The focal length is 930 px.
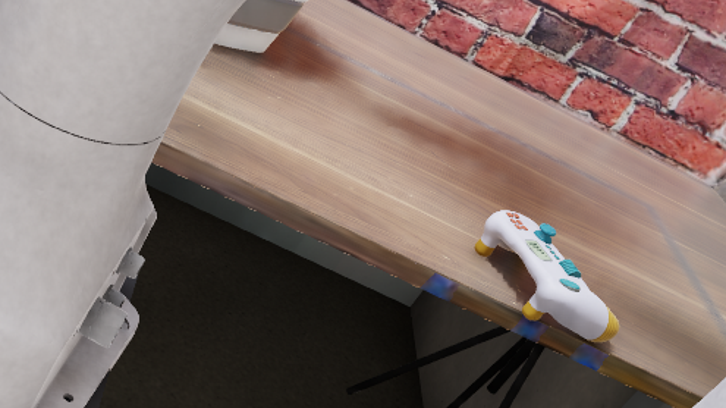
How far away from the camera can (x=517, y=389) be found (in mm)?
1890

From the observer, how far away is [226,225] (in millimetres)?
2514

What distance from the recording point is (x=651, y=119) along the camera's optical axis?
1658 millimetres

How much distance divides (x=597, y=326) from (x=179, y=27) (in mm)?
613

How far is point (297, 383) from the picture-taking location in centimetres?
211.6

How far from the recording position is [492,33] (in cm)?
157.1

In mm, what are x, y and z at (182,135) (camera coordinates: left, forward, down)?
(169, 857, -64)

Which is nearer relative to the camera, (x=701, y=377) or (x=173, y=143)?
(x=173, y=143)

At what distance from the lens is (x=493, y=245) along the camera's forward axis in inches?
38.47

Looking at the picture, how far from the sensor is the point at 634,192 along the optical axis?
1454mm

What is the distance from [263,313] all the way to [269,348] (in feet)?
0.42

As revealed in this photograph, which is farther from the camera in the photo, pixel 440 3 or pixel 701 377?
pixel 440 3

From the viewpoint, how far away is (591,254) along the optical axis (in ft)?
3.78

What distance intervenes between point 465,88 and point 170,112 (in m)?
1.02

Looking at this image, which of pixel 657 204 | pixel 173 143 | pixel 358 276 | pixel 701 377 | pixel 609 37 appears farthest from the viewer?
pixel 358 276

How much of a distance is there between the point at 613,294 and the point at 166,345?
115.0 cm

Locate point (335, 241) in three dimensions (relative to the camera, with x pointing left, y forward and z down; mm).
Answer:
(28, 884, 36)
